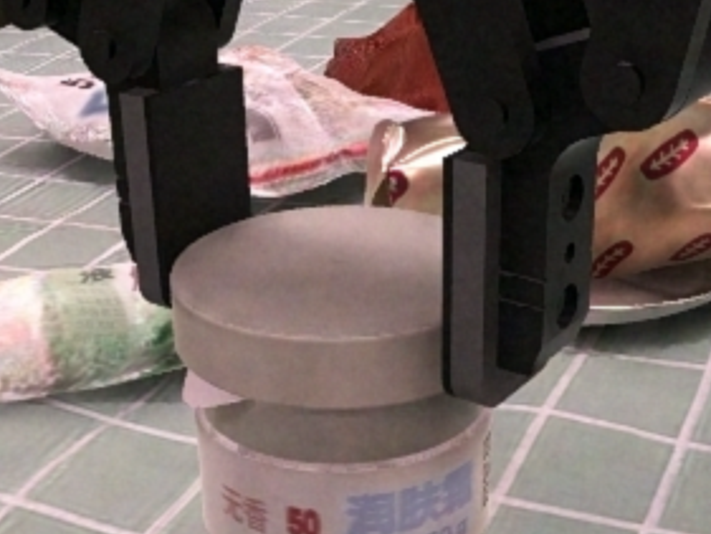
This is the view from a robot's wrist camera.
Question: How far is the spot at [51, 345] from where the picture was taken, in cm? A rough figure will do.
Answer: 39 centimetres

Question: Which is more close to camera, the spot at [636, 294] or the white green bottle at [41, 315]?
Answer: The white green bottle at [41, 315]

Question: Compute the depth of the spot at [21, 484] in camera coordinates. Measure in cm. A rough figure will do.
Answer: 36 centimetres

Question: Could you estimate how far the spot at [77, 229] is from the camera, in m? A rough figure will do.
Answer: 0.55 metres

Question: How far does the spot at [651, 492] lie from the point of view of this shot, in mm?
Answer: 356 millimetres

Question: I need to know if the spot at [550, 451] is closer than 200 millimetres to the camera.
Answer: Nope

